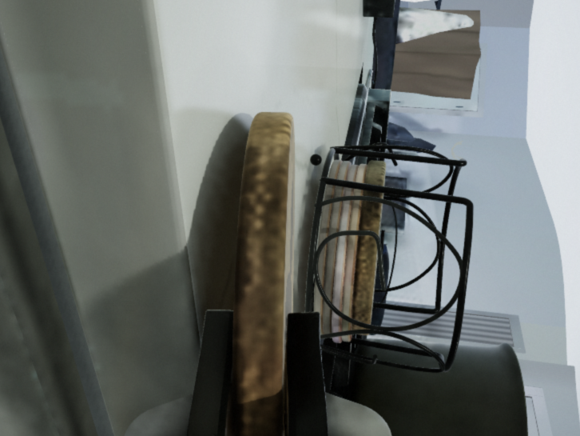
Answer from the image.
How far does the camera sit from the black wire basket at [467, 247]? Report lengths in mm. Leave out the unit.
271

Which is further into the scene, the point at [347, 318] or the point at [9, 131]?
point at [347, 318]

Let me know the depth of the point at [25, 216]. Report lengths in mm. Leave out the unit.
172

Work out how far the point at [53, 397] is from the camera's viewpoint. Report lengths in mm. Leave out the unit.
197

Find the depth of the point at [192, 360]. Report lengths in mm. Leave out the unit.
144

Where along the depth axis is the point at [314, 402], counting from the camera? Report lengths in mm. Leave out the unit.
111

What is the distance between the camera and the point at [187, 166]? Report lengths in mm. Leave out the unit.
119

